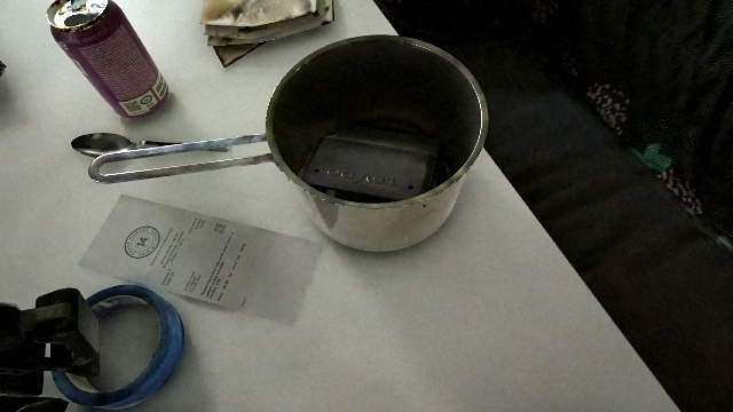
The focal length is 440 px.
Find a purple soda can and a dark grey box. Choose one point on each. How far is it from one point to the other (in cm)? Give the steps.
Purple soda can: at (110, 69), depth ~ 42.3 cm
Dark grey box: at (409, 169), depth ~ 34.7 cm
Offset in the image plane ~ 30.0 cm
Depth offset = 42.3 - 34.7 = 7.6 cm
Straight-line distance = sqrt(offset in the image plane**2 + depth offset**2) = sqrt(30.0**2 + 7.6**2) = 30.9 cm
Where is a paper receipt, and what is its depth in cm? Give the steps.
Location: (131, 251)
Opposite edges: (187, 296), (210, 216)
Size in the image = sqrt((210 - 187)**2 + (296 - 216)**2) = 83 px
Actual size ~ 7.9 cm
Depth = focal length * actual size / size in the image = 440 * 7.9 / 83 = 41.9 cm
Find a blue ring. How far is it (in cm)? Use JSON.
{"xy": [156, 379], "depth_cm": 33.8}
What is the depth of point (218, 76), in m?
0.518
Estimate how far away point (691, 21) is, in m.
0.589
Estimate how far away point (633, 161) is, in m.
0.677
